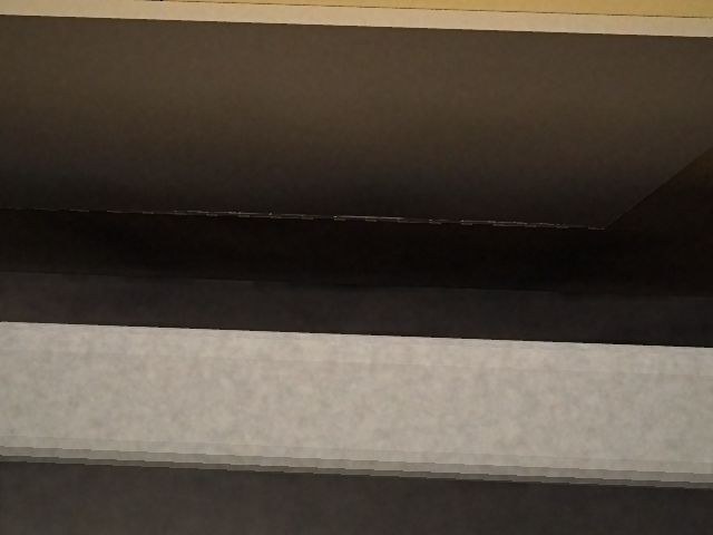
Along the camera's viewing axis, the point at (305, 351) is 42.2 cm out.
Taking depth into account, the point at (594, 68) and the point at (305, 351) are 11.8 cm apart.
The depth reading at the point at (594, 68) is 44.0 cm.
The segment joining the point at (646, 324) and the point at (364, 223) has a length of 63.8 cm.
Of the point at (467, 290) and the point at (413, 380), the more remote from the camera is the point at (467, 290).
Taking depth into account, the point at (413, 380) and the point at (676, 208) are 36.7 cm apart.
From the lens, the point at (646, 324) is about 144.2 cm away.
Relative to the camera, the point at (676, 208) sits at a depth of 75.2 cm.
